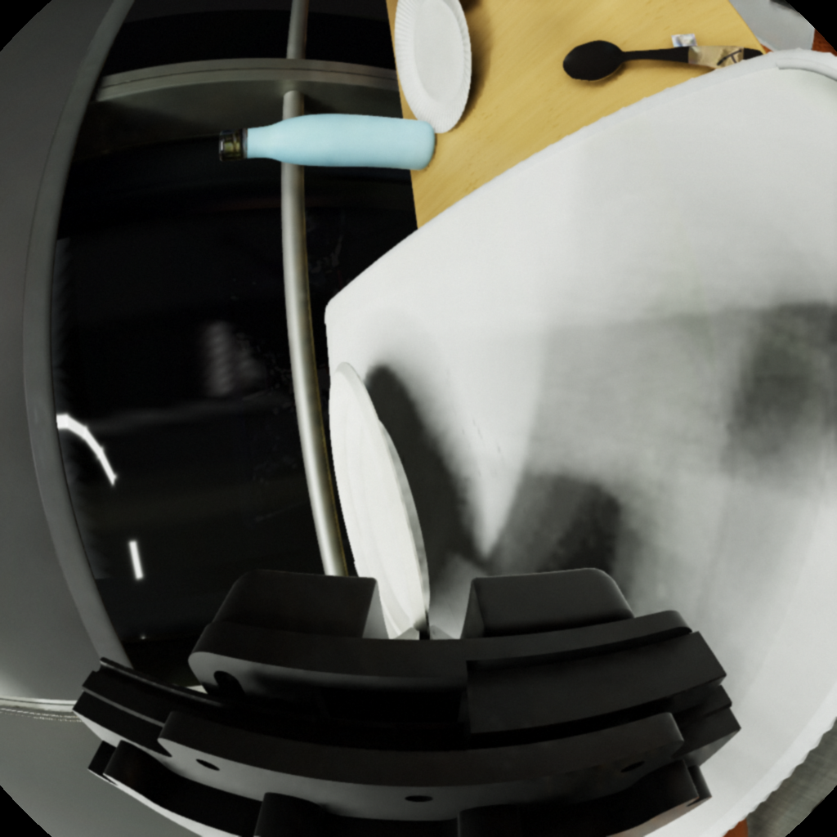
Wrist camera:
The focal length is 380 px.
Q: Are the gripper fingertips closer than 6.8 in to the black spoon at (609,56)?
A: No.
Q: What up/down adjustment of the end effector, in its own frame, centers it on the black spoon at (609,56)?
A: 12.7 in up.
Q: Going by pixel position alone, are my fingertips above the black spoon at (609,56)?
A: No.
